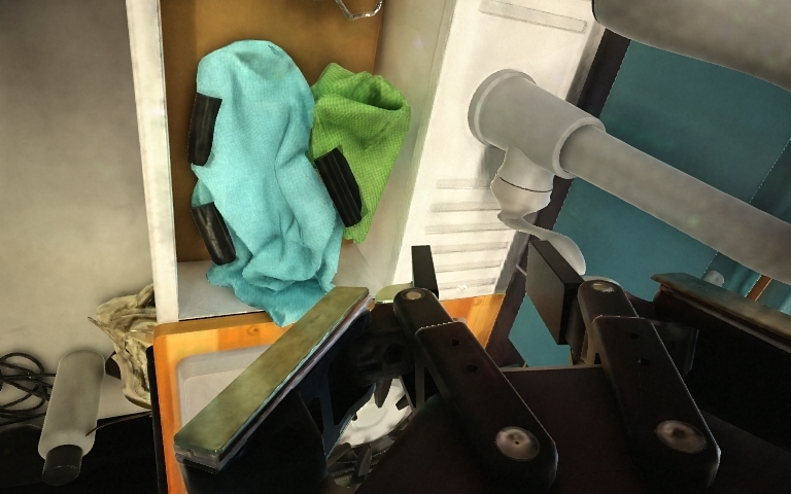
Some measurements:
How far in front of the tool tip does the green cloth near 362,116 sit along the gripper's pointing direction, ignoring sideways offset?
1) 3 inches
2) 2 inches
3) 7 inches
4) 5 inches
4
If the gripper moves 5 inches in the direction it points, is it still short of the gray faucet near 608,153, or not?
1) Yes
2) No
2
Whether the light blue cloth near 295,228 is to the gripper's right.
1) Yes
2) No
2
Is the gripper to the left of the gray faucet near 608,153 in the image?
1) No
2) Yes
2
